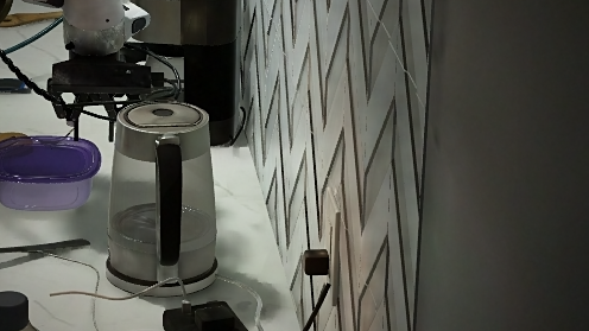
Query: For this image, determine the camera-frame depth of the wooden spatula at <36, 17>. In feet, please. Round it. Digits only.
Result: 13
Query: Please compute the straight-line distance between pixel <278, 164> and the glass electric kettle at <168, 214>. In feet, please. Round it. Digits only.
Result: 1
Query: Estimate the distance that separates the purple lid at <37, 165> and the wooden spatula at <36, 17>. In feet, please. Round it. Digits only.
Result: 3
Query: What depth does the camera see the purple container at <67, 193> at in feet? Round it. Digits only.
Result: 10
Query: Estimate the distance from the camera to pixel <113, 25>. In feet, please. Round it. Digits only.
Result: 10
